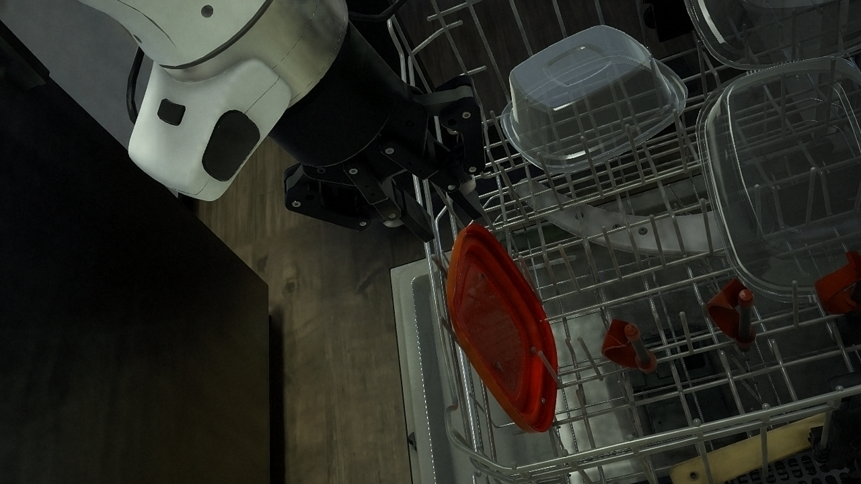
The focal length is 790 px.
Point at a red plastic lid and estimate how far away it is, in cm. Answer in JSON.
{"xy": [504, 329], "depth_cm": 69.4}
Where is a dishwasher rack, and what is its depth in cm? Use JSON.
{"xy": [649, 236], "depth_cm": 78.6}
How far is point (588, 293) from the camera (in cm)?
115.1
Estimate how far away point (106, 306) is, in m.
1.004
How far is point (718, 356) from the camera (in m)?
1.041
